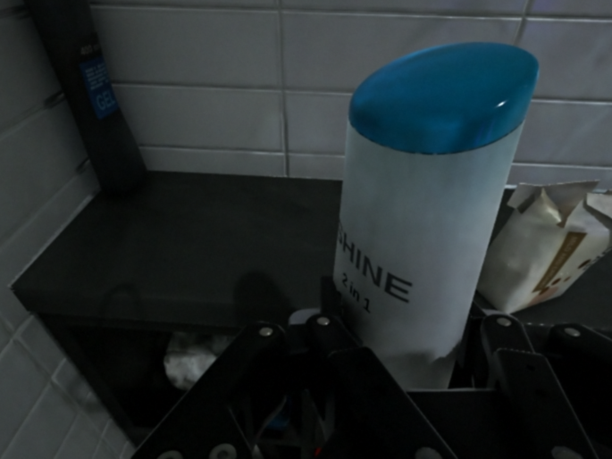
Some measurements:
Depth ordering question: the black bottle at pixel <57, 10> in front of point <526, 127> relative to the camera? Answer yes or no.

Yes.

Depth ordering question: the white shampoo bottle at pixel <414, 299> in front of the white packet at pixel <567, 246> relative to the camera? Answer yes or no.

Yes.

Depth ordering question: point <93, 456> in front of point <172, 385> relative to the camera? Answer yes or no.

Yes.

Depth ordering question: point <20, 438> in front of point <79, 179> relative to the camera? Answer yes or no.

Yes.

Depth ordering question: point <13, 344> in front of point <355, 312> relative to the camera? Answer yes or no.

No.

